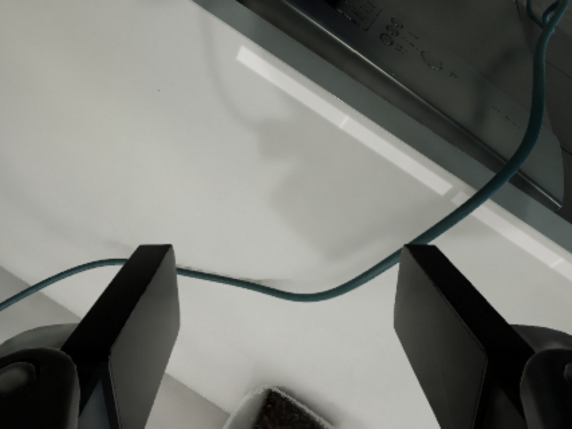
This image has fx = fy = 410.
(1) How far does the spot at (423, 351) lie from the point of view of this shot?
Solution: Close to 77 mm.
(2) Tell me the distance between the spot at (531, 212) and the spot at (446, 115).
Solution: Estimated: 93 mm.
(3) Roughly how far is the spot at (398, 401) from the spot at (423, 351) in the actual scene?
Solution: Roughly 470 mm.
